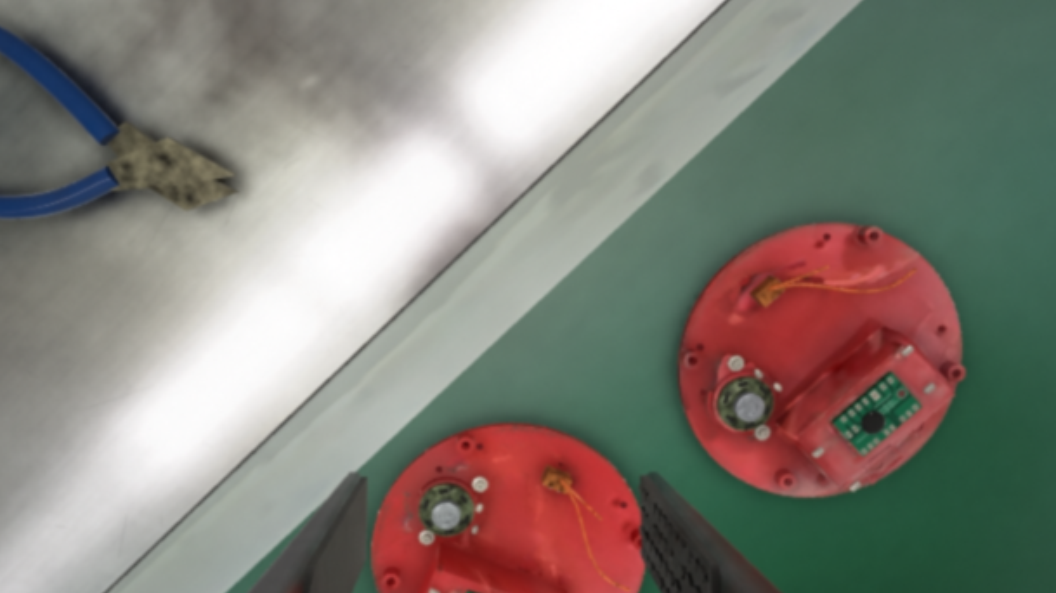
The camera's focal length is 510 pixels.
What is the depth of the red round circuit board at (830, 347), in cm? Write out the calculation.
Physical size: about 12.7 cm
Edge pixels: (717, 461), (922, 256)
Apparent size = sqrt((922 - 717)^2 + (461 - 256)^2) = 290 px
Distance = focal length * physical size / apparent size = 510 * 12.7 / 290 = 22.3 cm
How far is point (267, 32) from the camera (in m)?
0.21
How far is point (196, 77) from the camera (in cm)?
21.1
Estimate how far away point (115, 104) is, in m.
0.21
